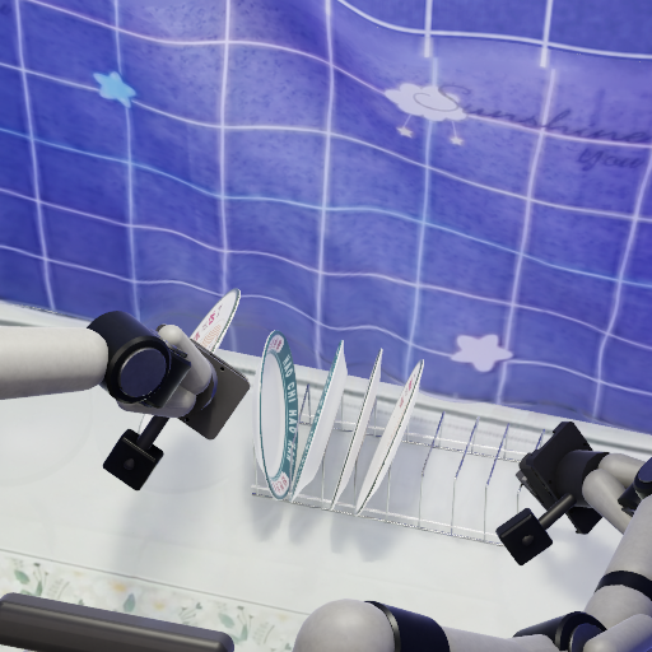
Checking: how far is the orange sunburst plate at 215,333 from the green rimmed white plate at 284,401, in centimetres?

Approx. 25 cm

Checking: how far is the point at 381,641 from the point at 63,345, in centimetres?

Approx. 37 cm

Checking: how far is the point at 284,354 from the point at 450,439, in centimetres?

Approx. 21 cm

Checking: how far is the point at 642,464 from the point at 38,359, in centimetres?

Approx. 68 cm

Find out if the orange sunburst plate at 215,333 is farther than 400 cm from the camera

No

